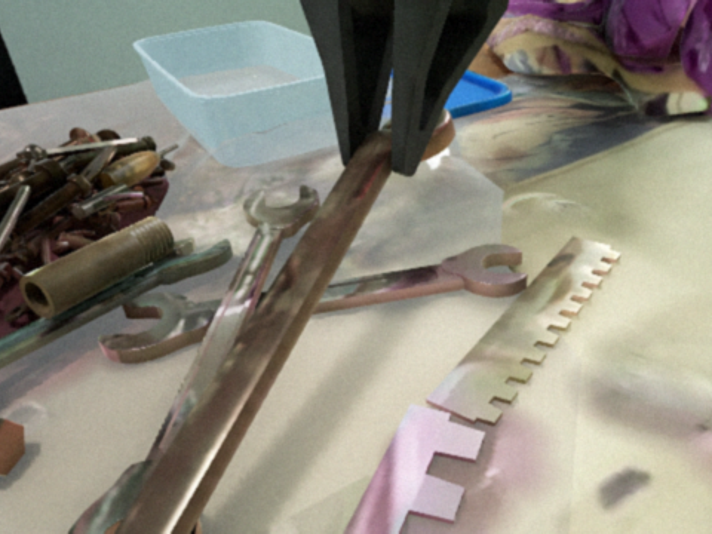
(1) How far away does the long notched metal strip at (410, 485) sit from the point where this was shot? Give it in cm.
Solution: 15.4
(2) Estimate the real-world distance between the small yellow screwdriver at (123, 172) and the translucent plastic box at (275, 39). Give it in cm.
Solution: 24.1
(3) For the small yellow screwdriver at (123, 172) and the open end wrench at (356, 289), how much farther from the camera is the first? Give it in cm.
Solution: 5.5
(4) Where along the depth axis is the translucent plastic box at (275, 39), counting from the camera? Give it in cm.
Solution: 47.9
